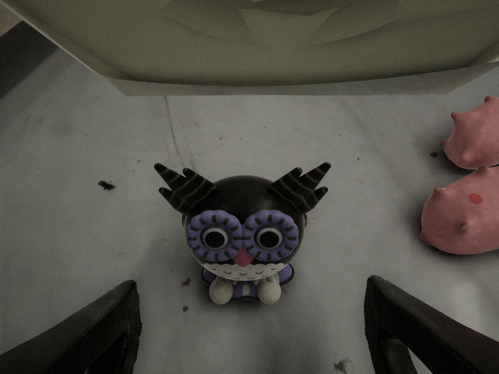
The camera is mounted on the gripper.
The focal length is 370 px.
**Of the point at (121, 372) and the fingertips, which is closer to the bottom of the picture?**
the point at (121, 372)

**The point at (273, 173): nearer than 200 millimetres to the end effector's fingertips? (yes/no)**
yes

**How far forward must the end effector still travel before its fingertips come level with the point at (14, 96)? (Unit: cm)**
13.0 centimetres

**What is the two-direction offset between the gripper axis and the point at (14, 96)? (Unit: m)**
0.135 metres to the left; 0.033 metres up

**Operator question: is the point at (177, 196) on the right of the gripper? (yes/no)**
no

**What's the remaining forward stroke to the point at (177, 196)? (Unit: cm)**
1.4 centimetres

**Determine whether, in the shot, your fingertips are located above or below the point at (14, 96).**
below

